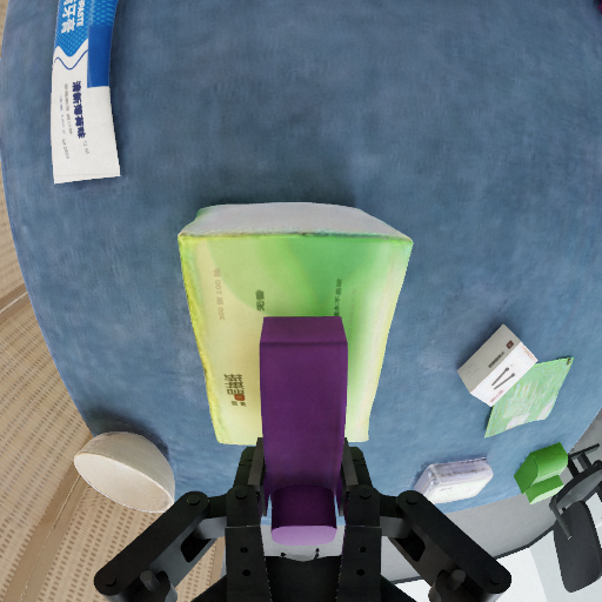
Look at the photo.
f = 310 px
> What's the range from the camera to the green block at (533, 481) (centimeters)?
I'd estimate 29.8 centimeters.
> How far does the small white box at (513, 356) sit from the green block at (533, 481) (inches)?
It's about 11.1 inches.
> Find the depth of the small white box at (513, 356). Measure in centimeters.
20.0 centimeters or so.
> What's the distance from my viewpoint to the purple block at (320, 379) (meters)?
The camera is 0.109 meters from the purple block at (320, 379).
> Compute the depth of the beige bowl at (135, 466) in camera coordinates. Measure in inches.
9.1 inches from the camera.
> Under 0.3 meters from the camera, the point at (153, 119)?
yes
